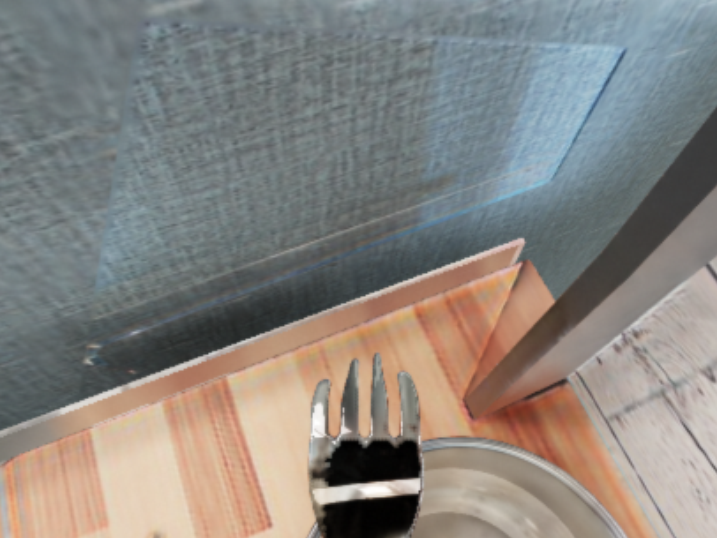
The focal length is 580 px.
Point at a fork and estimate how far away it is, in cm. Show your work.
Location: (369, 498)
Edge pixels: (307, 462), (423, 462)
Span in pixels = 423 - 307 = 116 px
Real span ~ 2.7 cm
Depth = focal length * real span / span in pixels = 580 * 2.7 / 116 = 13.5 cm
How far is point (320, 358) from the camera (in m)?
0.267
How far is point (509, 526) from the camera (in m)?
0.233
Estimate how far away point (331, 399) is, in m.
0.258
